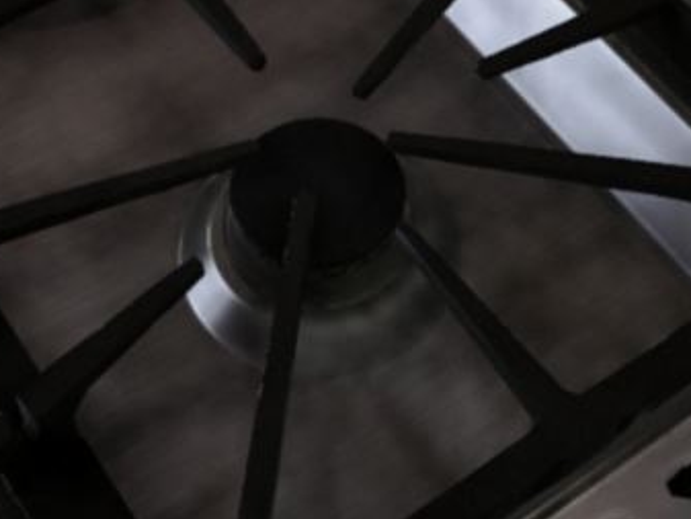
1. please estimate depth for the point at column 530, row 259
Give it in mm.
About 515 millimetres.
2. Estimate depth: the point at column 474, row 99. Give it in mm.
It's about 554 millimetres away.
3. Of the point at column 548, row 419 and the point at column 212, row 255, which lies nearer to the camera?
The point at column 548, row 419 is nearer the lens.
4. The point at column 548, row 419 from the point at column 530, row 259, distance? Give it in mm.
My estimate is 127 millimetres.
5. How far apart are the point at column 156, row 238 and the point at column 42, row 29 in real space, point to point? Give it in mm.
120 millimetres
